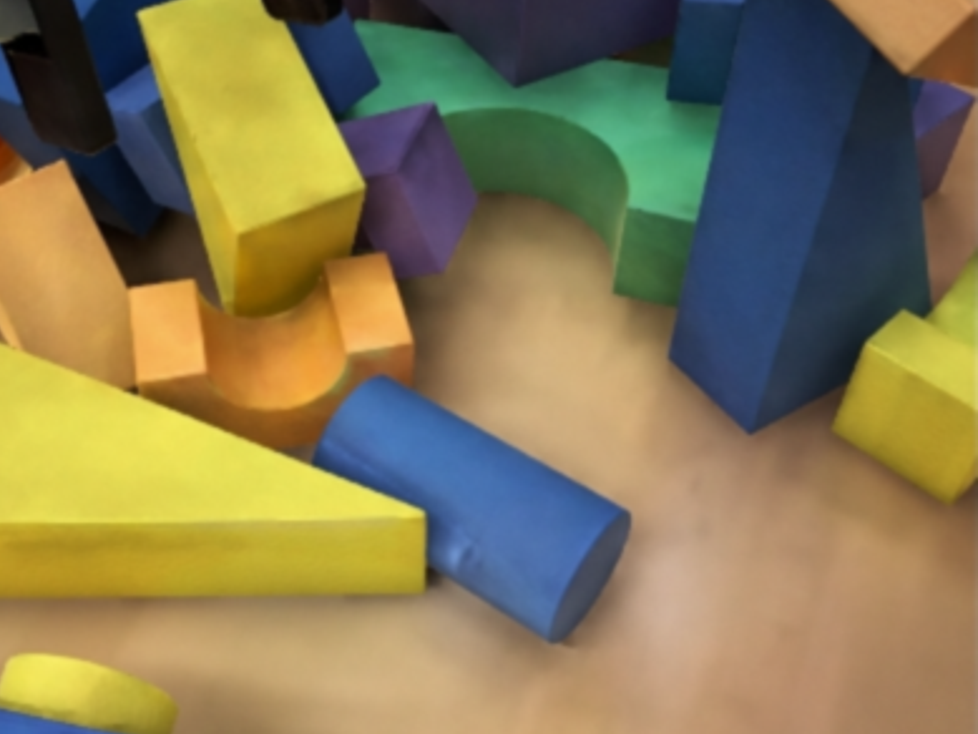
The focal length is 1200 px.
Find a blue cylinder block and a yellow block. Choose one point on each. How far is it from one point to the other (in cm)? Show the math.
Blue cylinder block: pixel (483, 521), depth ~ 29.0 cm
Yellow block: pixel (257, 79), depth ~ 32.6 cm
Difference across the image ~ 12.9 cm
Depth difference = 32.6 - 29.0 = 3.6 cm
Distance = sqrt(difference across the image**2 + depth difference**2) = sqrt(12.9**2 + 3.6**2) = 13.4 cm
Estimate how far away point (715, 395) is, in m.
0.352
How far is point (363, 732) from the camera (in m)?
0.292
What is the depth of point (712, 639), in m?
0.303
